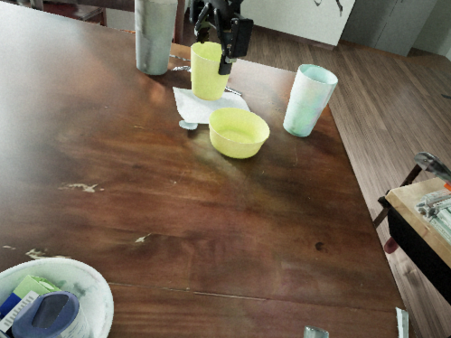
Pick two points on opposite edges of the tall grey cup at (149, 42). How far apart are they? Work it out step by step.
Real size ≈ 16.3 cm
Opposite edges: (145, 73), (155, 2)
Apparent size = √((155 - 145)² + (73 - 2)²) = 72 px
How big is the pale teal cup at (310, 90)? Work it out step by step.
Real size ≈ 15.8 cm
Opposite edges: (290, 133), (321, 67)
Apparent size = √((321 - 290)² + (133 - 67)²) = 73 px
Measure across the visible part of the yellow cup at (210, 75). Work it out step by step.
Real size ≈ 10.6 cm
Opposite edges: (210, 42), (210, 101)
Apparent size = 101 - 42 = 59 px
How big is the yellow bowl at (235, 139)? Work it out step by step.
Real size ≈ 11.8 cm
Opposite edges: (209, 132), (269, 132)
Apparent size = 269 - 209 = 60 px
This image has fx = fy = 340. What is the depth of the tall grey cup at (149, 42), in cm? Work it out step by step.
Distance = focal length × real size / apparent size = 340 × 16.3 / 72 = 77.0 cm
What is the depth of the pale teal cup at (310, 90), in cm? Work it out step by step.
Distance = focal length × real size / apparent size = 340 × 15.8 / 73 = 73.6 cm
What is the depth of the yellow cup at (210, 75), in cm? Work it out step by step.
Distance = focal length × real size / apparent size = 340 × 10.6 / 59 = 61.1 cm
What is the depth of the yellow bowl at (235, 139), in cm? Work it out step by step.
Distance = focal length × real size / apparent size = 340 × 11.8 / 60 = 66.9 cm
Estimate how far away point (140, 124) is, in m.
0.653
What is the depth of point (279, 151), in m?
0.706
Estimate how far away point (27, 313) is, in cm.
31.0
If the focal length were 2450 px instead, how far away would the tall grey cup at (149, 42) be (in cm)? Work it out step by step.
Distance = focal length × real size / apparent size = 2450 × 16.3 / 72 = 554.7 cm
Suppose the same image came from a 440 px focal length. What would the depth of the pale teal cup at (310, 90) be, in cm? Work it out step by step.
Distance = focal length × real size / apparent size = 440 × 15.8 / 73 = 95.2 cm
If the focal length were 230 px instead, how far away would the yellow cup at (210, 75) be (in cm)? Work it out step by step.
Distance = focal length × real size / apparent size = 230 × 10.6 / 59 = 41.3 cm
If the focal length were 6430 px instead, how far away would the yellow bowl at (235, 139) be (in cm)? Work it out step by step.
Distance = focal length × real size / apparent size = 6430 × 11.8 / 60 = 1264.6 cm
